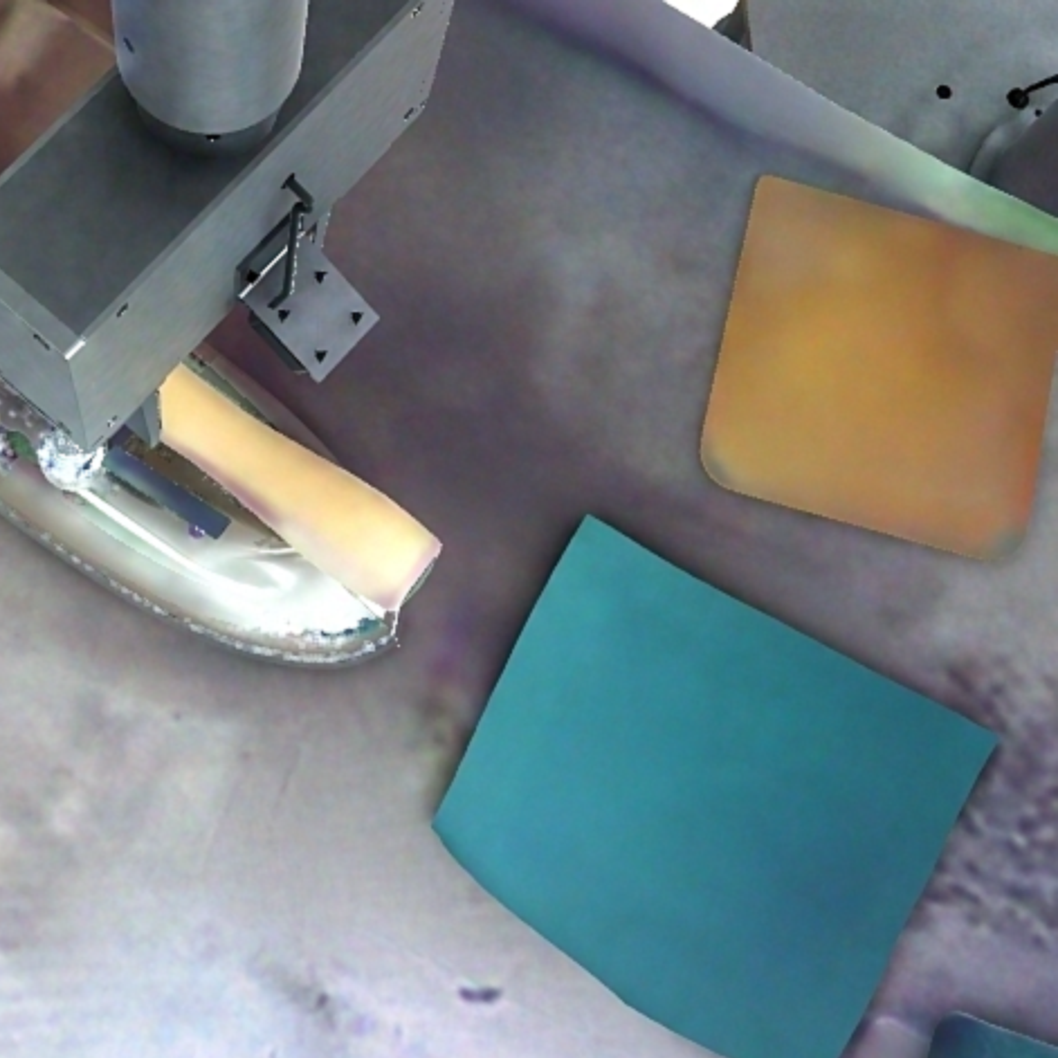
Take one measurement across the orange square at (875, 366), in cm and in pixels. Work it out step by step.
Actual span ~ 15.4 cm
Opposite edges: (726, 326), (1046, 414)
Span in pixels = sqrt((1046 - 726)**2 + (414 - 326)**2) = 332 px
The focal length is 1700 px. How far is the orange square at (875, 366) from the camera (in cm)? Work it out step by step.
Depth = focal length * actual span / span in pixels = 1700 * 15.4 / 332 = 78.9 cm
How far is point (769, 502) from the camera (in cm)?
76.8
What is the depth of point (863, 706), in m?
0.738
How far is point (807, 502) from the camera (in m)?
0.767
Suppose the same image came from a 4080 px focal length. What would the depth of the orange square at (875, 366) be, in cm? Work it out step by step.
Depth = focal length * actual span / span in pixels = 4080 * 15.4 / 332 = 189.3 cm
